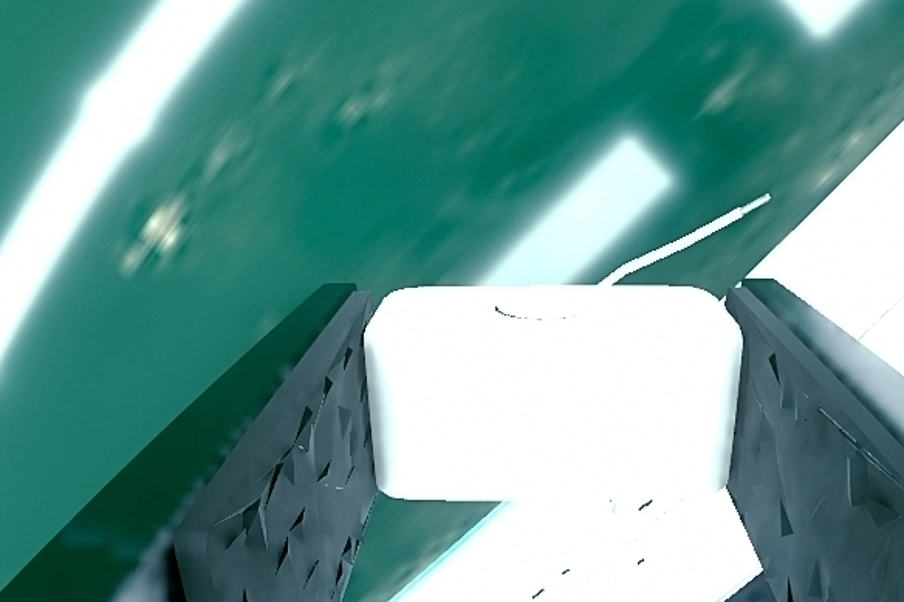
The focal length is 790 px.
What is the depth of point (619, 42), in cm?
10.6
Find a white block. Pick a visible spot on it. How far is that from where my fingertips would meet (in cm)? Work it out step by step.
Where the fingertips would meet: at (550, 378), depth ≈ 9.0 cm
White block: at (511, 426), depth ≈ 7.7 cm
Ahead = object depth − fingertip depth = 7.7 − 9.0 = -1.3 cm
Right of the fingertips ≈ -0.5 cm
Down from the fingertips ≈ 0.4 cm
Straight-line distance = √(ahead² + right² + down²) = √((-1.3)² + (-0.5)² + 0.4²) = 1.4 cm
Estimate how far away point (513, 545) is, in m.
0.132
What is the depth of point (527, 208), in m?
0.115
